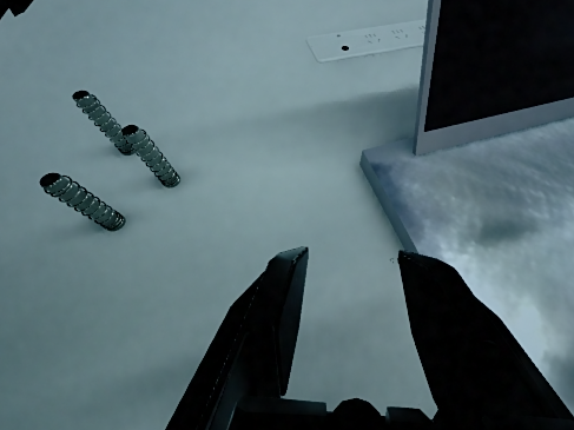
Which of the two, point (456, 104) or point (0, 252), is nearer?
point (456, 104)

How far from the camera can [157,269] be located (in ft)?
0.685

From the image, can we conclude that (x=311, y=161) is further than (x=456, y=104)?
Yes

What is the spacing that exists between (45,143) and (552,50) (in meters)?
0.461

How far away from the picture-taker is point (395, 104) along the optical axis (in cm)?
27.7

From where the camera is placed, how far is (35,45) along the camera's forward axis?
1.278 feet

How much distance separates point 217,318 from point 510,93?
0.293m

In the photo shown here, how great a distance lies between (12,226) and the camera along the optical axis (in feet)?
0.799

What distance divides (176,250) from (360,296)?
0.490 feet

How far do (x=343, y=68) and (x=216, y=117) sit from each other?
0.170 metres

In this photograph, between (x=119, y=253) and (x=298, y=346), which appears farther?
(x=119, y=253)

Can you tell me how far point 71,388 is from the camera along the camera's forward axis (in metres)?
0.175

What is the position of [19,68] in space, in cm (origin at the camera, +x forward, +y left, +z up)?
(36.3, 31.5, 17.5)

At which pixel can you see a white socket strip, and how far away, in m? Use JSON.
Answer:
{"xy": [323, 53], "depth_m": 0.330}

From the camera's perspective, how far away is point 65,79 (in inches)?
13.61

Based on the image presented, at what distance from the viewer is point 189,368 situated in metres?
0.171

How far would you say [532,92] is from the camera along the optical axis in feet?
0.621

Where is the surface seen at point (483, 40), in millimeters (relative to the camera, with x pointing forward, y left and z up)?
(157, -137, 119)
